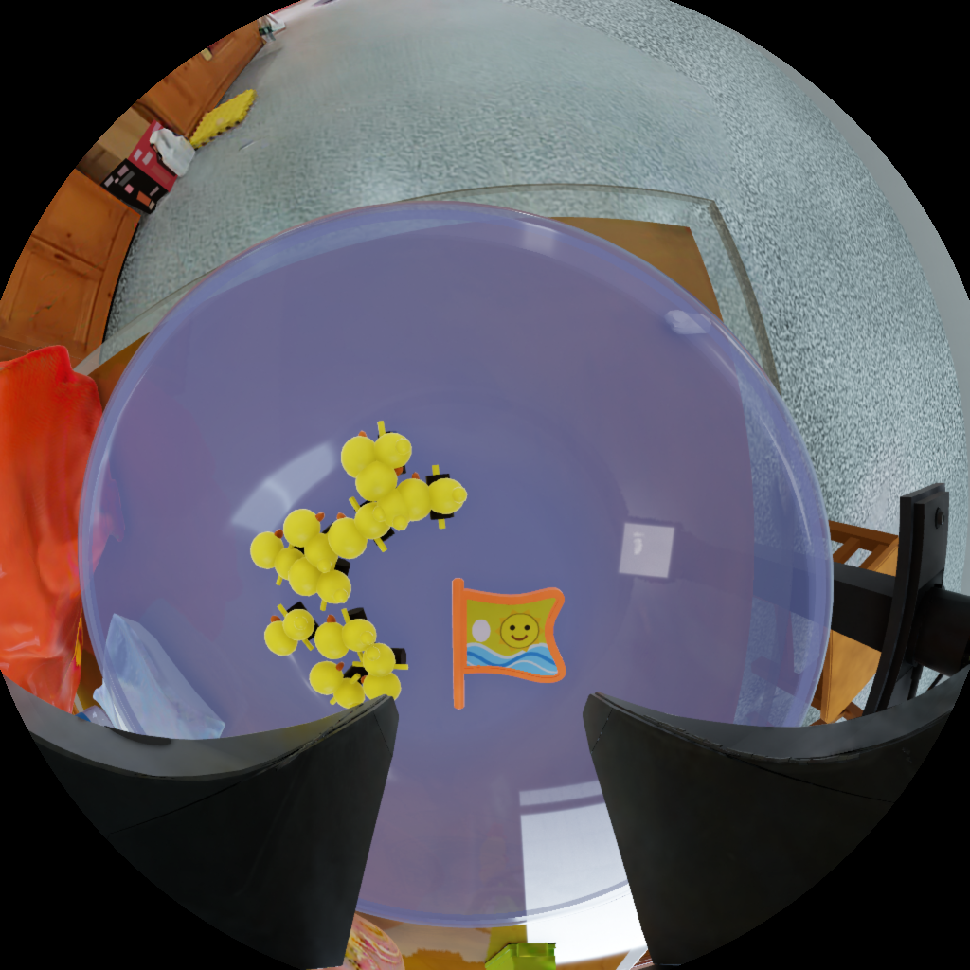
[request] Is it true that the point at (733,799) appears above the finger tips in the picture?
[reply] no
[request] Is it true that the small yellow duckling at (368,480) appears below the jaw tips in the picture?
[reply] no
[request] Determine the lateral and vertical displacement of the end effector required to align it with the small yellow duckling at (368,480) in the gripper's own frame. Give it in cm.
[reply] 4.0 cm left and 4.5 cm up
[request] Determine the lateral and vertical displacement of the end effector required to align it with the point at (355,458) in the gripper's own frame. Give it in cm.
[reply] 4.5 cm left and 5.2 cm up
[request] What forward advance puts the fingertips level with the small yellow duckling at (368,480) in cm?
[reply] 4.7 cm
